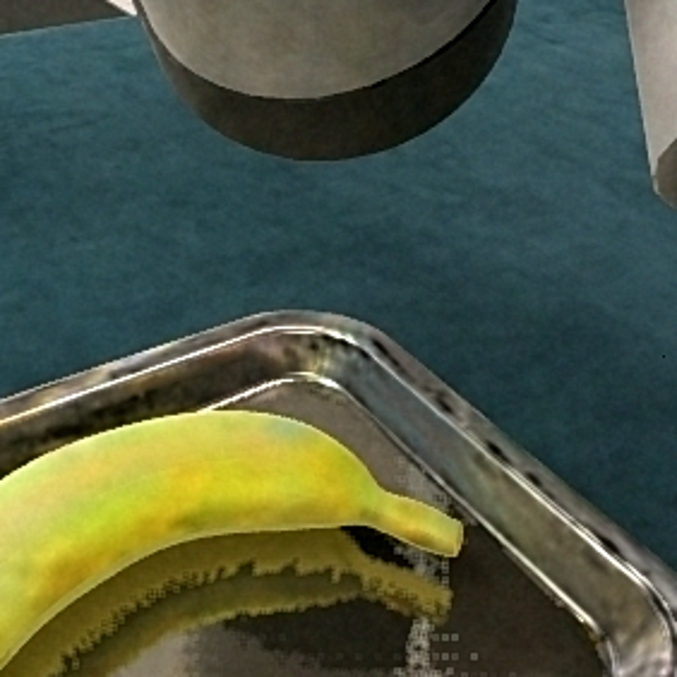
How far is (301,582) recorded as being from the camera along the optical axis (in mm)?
243

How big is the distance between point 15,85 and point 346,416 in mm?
320

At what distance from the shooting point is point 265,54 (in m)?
0.21

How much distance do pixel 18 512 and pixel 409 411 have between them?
12.4 centimetres

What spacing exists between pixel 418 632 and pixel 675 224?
258 mm

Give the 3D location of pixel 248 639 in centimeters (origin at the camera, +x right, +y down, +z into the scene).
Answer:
(-2.2, 7.5, 22.7)

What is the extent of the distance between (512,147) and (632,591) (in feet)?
0.96

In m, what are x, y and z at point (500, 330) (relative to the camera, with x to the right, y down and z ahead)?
(0.059, -0.002, 0.346)

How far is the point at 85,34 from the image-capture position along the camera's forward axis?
0.58 meters

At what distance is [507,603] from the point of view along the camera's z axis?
0.788ft

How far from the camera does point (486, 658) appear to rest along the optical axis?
226mm

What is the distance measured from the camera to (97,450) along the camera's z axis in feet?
0.75

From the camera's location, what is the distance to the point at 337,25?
0.20 metres

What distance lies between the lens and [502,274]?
378 millimetres

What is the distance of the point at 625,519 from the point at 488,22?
0.14 meters

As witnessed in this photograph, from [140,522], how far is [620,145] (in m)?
0.35

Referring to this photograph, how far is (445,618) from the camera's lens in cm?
23.5

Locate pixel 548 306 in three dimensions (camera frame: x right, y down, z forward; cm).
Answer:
(8.0, -1.1, 36.1)
